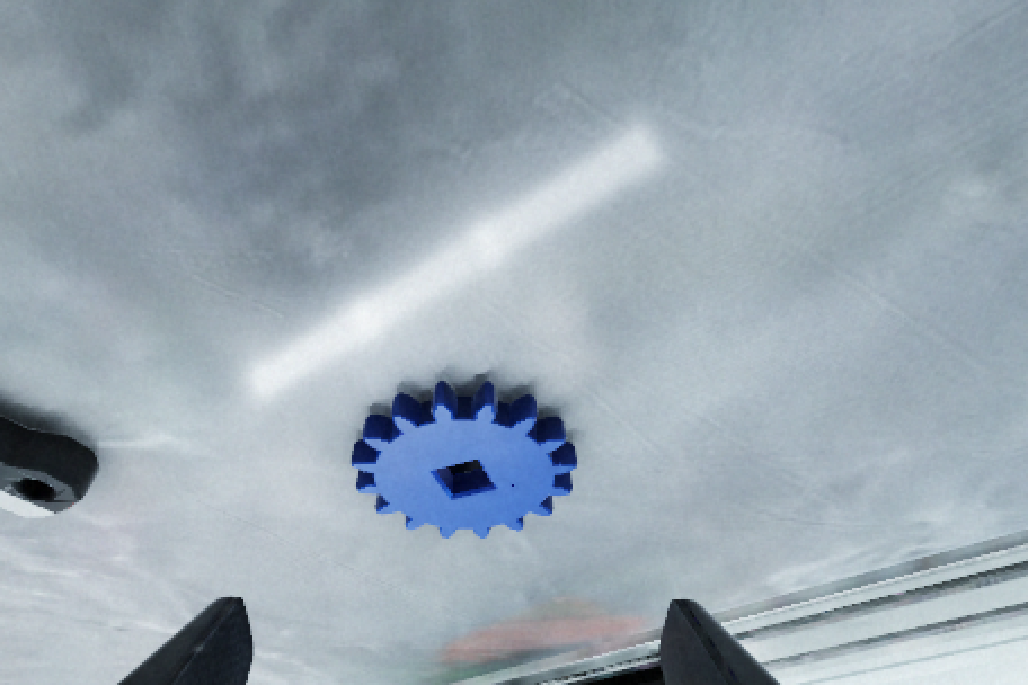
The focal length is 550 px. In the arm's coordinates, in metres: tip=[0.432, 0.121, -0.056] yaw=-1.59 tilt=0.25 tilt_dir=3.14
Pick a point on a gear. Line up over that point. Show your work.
Gear: at (424, 492)
Where the gripper would land: (463, 452)
Error right in the image ≈ -0.010 m
Error up in the image ≈ -0.015 m
Image right, in the arm's axes = (cos(yaw), sin(yaw)) = (cos(-1.59), sin(-1.59)) = (-0.019, -1.000)
Image up, in the arm's axes = (-sin(yaw), cos(yaw)) = (1.000, -0.019)
Move = error right × image right + error up × image up = -0.010 × (-0.019, -1.000) + (-0.015) × (1.000, -0.019) = (-0.015, 0.010) m
Target = tip + move = (0.432, 0.121) + (-0.015, 0.010) = (0.417, 0.131) m
Distance to move = √((-0.015)² + 0.010²) = 0.018 m
Already lined up (within 0.02 m)? 0.018 < 0.02, so yes
